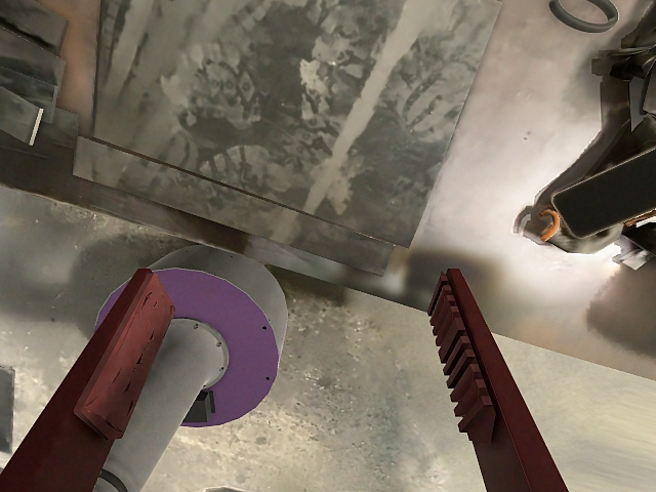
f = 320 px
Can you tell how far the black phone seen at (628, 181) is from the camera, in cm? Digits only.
43.0

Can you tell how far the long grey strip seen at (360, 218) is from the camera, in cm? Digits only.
48.2

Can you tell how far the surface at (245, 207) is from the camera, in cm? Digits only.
47.6

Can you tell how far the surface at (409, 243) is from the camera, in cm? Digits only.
49.4

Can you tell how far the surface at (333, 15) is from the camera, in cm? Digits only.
40.9

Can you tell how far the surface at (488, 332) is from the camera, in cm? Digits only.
8.7

